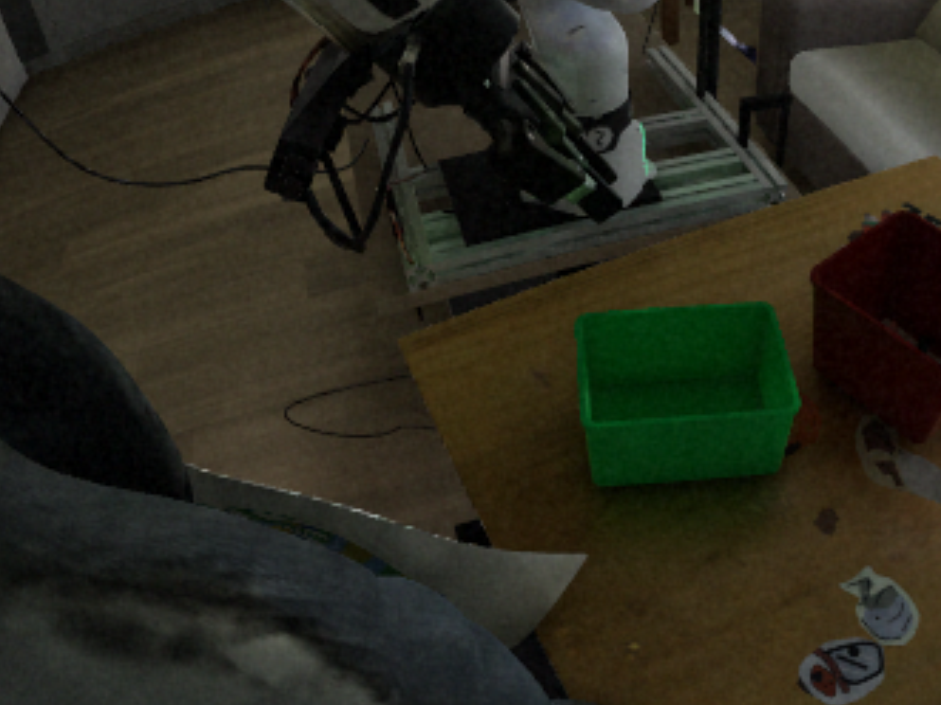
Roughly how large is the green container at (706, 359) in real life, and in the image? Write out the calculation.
Physical size: about 14.6 cm
Opposite edges: (580, 401), (795, 384)
Size in the image = sqrt((795 - 580)^2 + (401 - 384)^2) = 216 px
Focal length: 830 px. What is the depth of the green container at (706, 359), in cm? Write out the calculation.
Distance from the camera = focal length * physical size / size in the image = 830 * 14.6 / 216 = 56.1 cm
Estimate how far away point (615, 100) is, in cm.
94.1
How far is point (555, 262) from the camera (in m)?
1.07
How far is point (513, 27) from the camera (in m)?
0.41
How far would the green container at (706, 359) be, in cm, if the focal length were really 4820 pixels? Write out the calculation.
Distance from the camera = focal length * physical size / size in the image = 4820 * 14.6 / 216 = 325.8 cm
